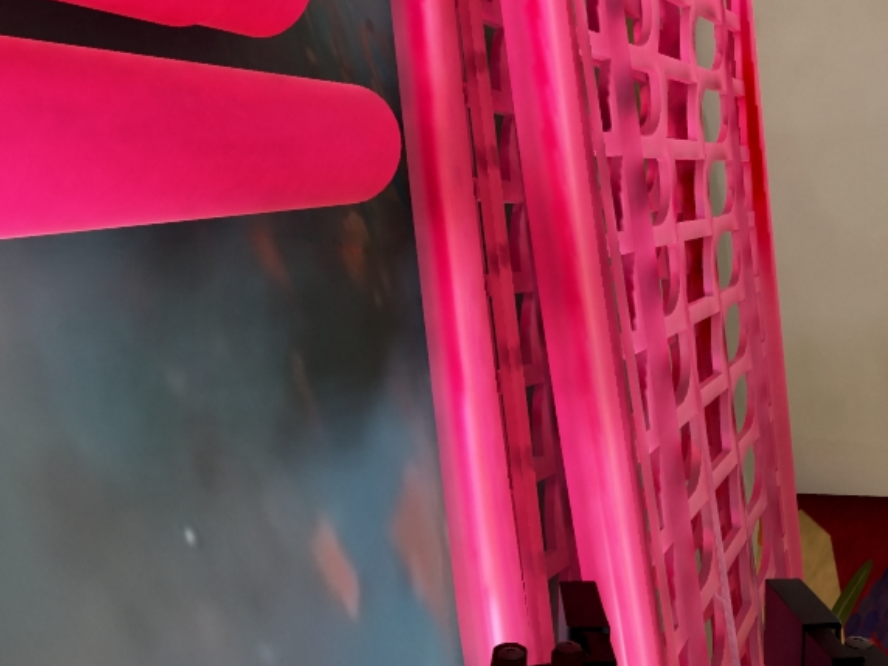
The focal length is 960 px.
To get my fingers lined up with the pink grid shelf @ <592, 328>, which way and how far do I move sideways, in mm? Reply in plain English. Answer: The lateral move that lines the hand up with the pink grid shelf @ <592, 328> is 11 millimeters left.
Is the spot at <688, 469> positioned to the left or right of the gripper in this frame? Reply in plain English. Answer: To grasp the spot at <688, 469>, the jaws have to slide right.
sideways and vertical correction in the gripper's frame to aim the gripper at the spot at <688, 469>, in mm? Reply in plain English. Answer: Aligning the claw with the spot at <688, 469> in the gripper's own frame takes 55 millimeters right and 34 millimeters down.
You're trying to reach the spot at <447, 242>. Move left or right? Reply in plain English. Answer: To grasp the spot at <447, 242>, the jaws have to slide left.
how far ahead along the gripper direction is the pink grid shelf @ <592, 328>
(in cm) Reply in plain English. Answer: The gripper's remaining advance to be level with the pink grid shelf @ <592, 328> is 5.5 centimeters.
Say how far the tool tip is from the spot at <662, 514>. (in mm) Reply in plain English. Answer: Measured from the fingertips, the spot at <662, 514> is 97 millimeters away.
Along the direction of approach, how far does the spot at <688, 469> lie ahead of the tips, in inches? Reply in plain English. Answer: To be level with the spot at <688, 469>, the gripper must still advance 8.9 inches.
